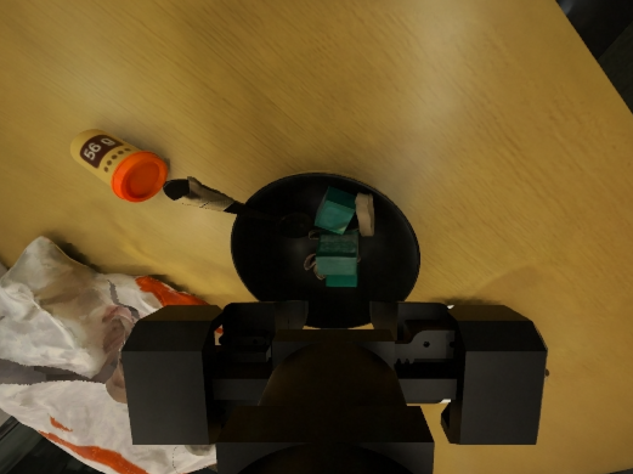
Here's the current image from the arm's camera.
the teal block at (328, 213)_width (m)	0.033
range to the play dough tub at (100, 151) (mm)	204
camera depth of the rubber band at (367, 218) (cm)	23.4
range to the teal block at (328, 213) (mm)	225
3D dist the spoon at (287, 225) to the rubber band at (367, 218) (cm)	8.3
